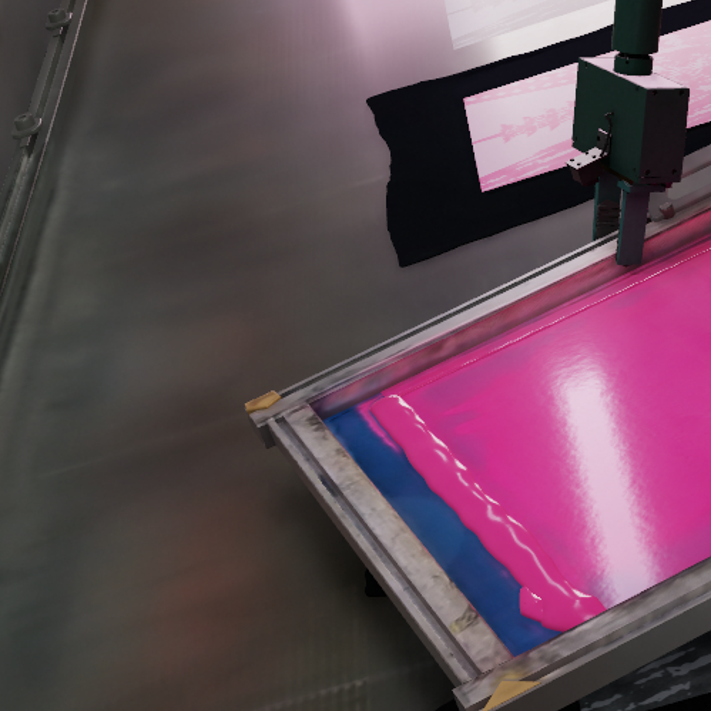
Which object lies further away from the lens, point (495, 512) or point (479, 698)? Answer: point (495, 512)
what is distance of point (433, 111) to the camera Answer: 2.68 m
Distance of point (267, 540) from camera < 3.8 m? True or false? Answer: true
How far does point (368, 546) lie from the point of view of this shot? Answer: 1.64 m
